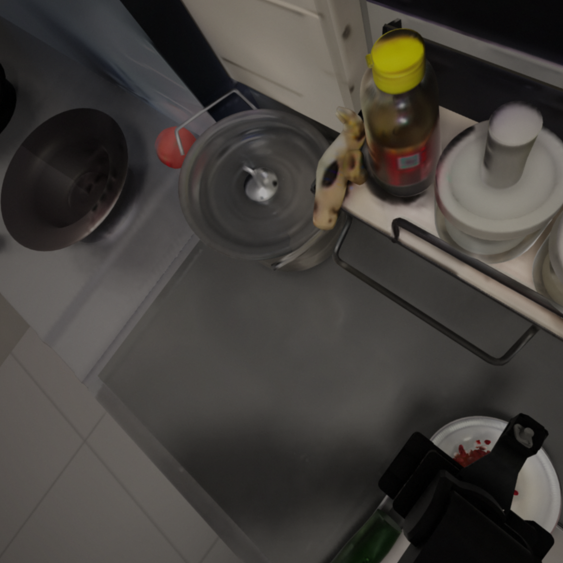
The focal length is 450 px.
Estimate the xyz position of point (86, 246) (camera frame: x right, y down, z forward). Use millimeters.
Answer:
(-368, -66, 831)

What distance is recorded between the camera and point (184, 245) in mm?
766

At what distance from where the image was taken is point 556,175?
0.27m

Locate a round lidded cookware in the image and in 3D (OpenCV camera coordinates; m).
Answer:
(257, 186), at (-0.032, -0.126, 0.586)

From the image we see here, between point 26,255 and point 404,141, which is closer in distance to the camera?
point 404,141

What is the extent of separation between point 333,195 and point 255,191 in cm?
22.4

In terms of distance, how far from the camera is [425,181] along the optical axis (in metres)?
0.36

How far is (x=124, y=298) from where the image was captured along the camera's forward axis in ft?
2.56

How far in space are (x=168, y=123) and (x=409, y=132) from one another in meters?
0.65

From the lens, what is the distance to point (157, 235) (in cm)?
79.3

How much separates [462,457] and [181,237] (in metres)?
0.54

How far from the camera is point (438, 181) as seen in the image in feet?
0.95

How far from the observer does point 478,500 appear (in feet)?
1.14

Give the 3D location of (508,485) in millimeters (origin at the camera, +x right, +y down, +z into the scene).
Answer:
(192, 172, 381)

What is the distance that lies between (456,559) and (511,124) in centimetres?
26.8

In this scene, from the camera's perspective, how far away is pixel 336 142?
0.38m

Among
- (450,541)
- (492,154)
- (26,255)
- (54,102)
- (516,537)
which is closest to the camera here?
(492,154)

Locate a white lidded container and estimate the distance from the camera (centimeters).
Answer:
(509,161), 24.6 centimeters

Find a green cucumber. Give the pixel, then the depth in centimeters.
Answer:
(381, 533), 53.0 centimeters
